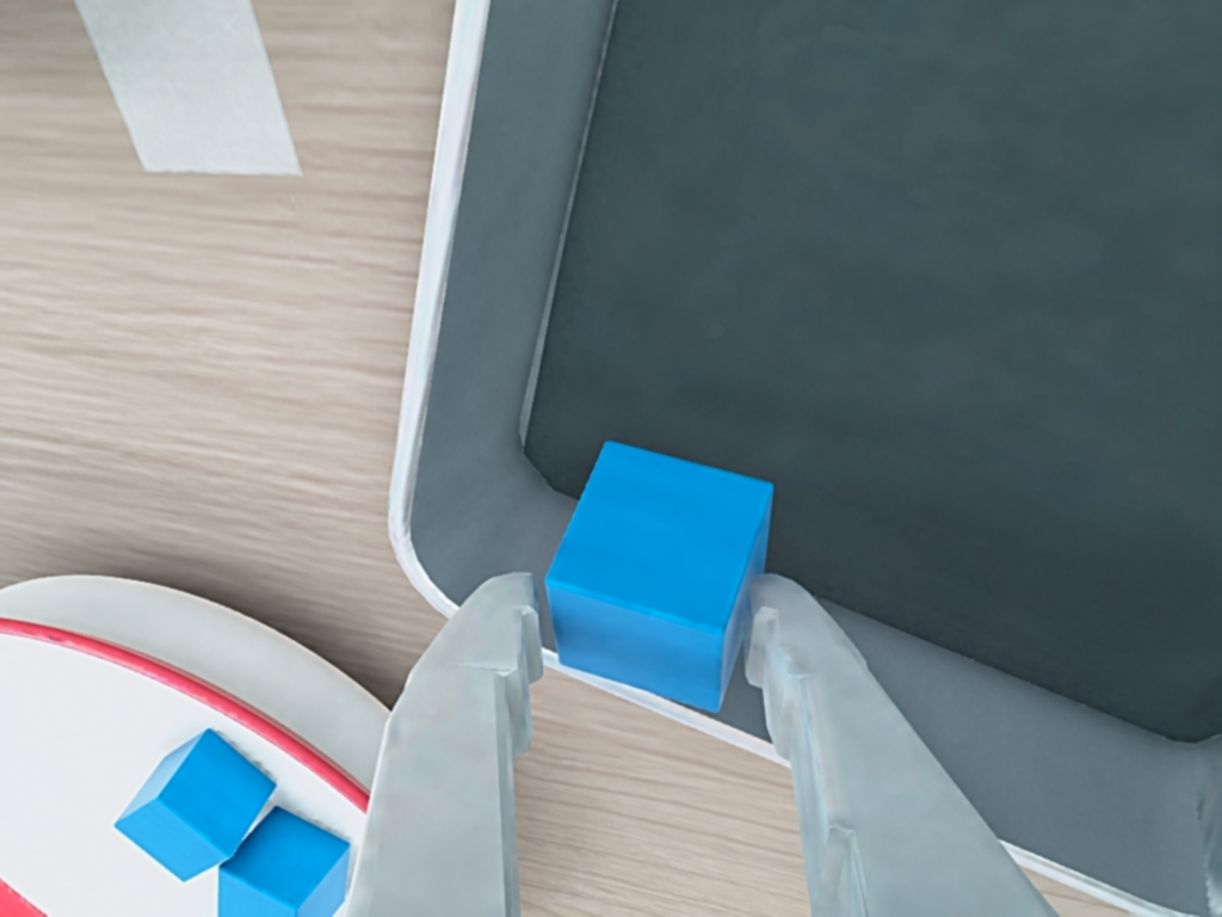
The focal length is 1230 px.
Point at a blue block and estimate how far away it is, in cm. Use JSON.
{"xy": [636, 602], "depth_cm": 13.0}
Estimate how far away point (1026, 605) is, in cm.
17.3
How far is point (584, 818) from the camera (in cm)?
24.7
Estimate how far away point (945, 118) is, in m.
0.135
